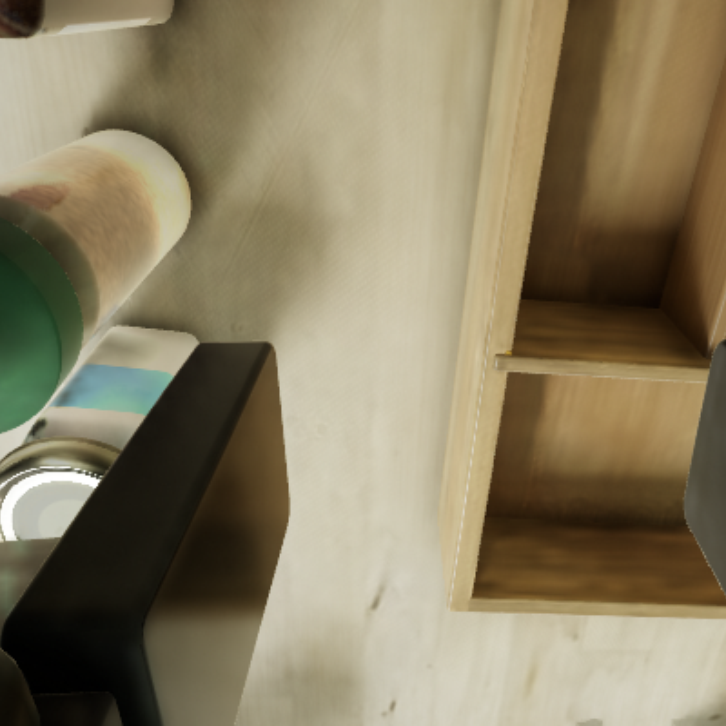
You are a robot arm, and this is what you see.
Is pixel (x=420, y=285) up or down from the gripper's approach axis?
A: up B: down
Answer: B: down
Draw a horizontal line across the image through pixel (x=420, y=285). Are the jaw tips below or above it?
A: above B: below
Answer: B: below
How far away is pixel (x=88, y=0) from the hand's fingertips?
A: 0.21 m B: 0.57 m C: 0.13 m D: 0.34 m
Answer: C: 0.13 m
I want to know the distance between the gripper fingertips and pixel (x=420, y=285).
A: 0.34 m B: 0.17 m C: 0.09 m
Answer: B: 0.17 m
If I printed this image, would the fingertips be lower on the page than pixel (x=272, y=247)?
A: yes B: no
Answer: A: yes
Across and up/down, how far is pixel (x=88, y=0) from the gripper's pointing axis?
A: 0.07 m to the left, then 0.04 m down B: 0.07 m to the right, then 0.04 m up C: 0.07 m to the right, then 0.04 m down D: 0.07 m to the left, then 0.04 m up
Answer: D: 0.07 m to the left, then 0.04 m up
